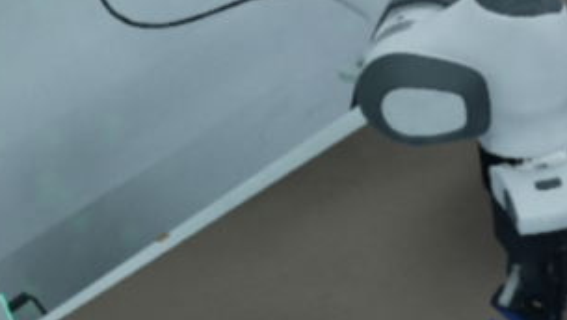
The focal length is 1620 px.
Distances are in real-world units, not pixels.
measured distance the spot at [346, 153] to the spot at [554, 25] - 0.58 m
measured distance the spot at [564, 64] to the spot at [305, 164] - 0.58 m
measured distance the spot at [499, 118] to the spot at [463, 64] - 0.06 m
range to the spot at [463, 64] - 1.29 m
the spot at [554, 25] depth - 1.27 m
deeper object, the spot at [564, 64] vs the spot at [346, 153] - the spot at [346, 153]
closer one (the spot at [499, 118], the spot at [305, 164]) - the spot at [499, 118]
